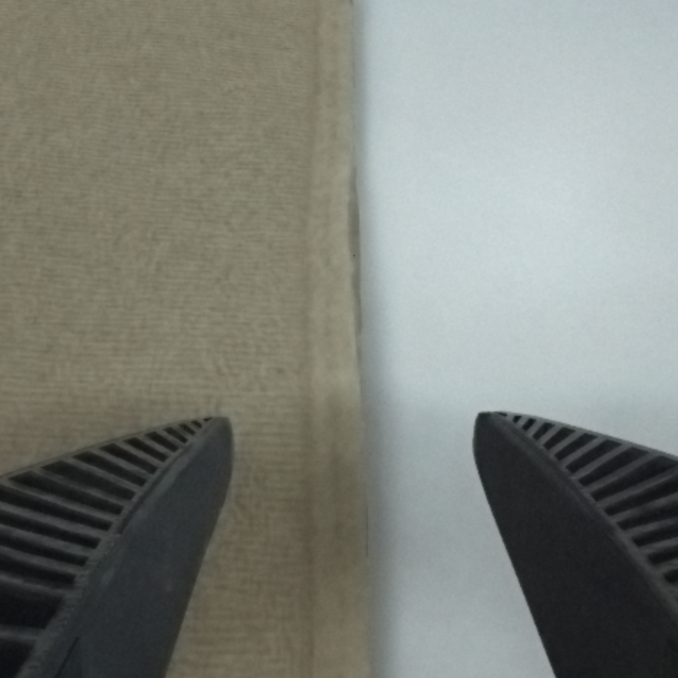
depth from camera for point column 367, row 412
around 16.8 cm
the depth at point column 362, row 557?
around 14.5 cm
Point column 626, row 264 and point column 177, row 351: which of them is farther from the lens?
point column 626, row 264
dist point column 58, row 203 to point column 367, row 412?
around 9.9 cm
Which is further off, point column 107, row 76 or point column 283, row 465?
point column 107, row 76
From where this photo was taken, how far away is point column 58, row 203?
around 17.9 cm
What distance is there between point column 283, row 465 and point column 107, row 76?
around 13.1 cm
